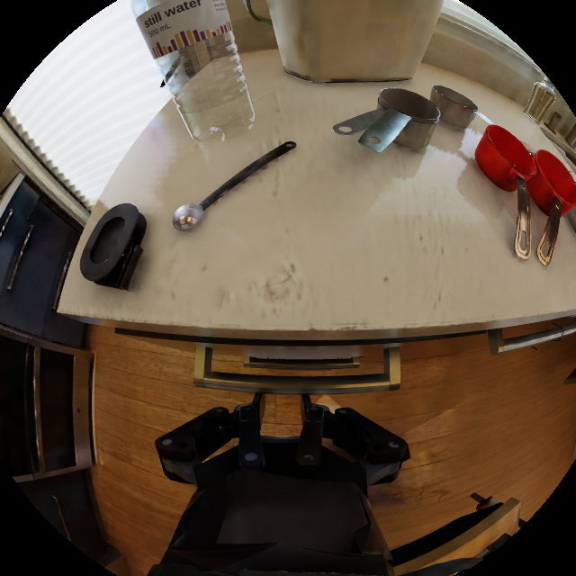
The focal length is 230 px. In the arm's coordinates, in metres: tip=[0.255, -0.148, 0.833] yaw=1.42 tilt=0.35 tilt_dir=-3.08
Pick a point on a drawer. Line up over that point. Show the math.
Drawer: pixel (250, 363)
Going straight down, the gripper lands at: (301, 377)
Error right in the picture ≈ -0.060 m
Error up in the picture ≈ 0.036 m
Picture right, in the arm's axes = (cos(yaw), sin(yaw)) = (cos(1.42), sin(1.42)) = (0.150, 0.989)
Picture up, in the arm's axes = (-sin(yaw), cos(yaw)) = (-0.989, 0.150)
Move = error right × picture right + error up × picture up = -0.060 × (0.150, 0.989) + 0.036 × (-0.989, 0.150) = (-0.045, -0.054) m
Goal = tip + move = (0.255, -0.148) + (-0.045, -0.054) = (0.210, -0.202) m
Length of the move = √((-0.045)² + (-0.054)²) = 0.070 m
Already lined up (within 0.02 m)? 0.070 ≥ 0.02, so no
